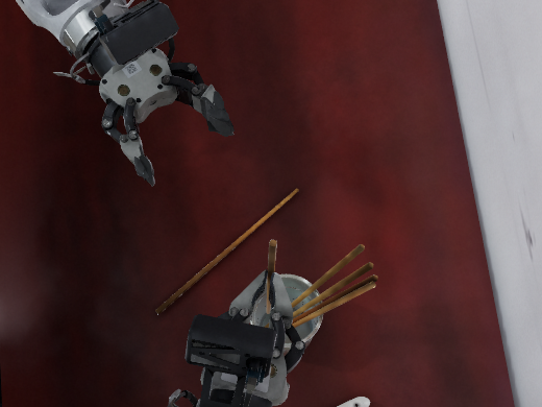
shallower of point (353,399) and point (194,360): point (194,360)
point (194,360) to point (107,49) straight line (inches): 12.5
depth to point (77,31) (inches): 37.7
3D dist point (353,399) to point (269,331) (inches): 15.8
